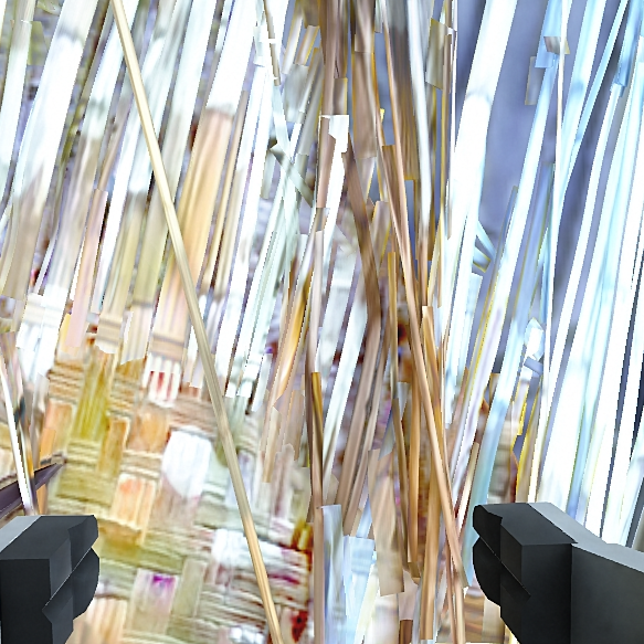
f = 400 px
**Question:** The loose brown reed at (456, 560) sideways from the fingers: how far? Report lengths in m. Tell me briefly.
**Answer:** About 0.114 m to the right, I think.

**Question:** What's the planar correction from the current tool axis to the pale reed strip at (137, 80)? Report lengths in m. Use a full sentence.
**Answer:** Move 0.099 m to the left and 0.204 m up to align with the pale reed strip at (137, 80).

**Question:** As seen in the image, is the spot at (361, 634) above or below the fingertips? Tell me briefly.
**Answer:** In the image, the spot at (361, 634) is below the fingertips.

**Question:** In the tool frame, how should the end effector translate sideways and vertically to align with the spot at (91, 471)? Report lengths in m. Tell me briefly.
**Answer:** It's 0.143 m to the left and 0.075 m down.

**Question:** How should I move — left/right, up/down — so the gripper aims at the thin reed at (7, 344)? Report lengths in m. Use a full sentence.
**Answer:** Move the gripper 0.198 m to the left and 0.022 m up.

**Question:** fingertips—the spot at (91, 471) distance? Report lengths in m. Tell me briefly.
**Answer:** That's about 0.270 m.

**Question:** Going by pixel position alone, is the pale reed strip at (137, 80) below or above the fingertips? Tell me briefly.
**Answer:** The pale reed strip at (137, 80) appears above the fingertips in the picture.

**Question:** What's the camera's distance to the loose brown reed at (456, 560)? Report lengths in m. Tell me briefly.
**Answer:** Its depth is about 0.265 m.

